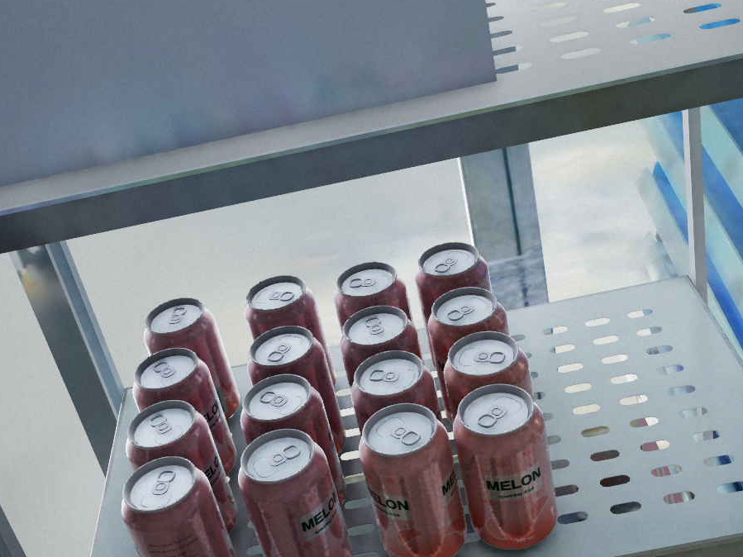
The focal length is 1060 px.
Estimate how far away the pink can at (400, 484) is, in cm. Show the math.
Physical size ≈ 6.3 cm
Opposite edges: (368, 492), (456, 473)
Size in the image = √((456 − 368)² + (492 − 473)²) = 90 px
Depth = focal length × physical size ÷ size in the image = 1060 × 6.3 ÷ 90 = 74.2 cm
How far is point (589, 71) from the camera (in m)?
0.581
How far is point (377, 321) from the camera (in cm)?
86.4
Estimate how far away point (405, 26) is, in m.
0.577
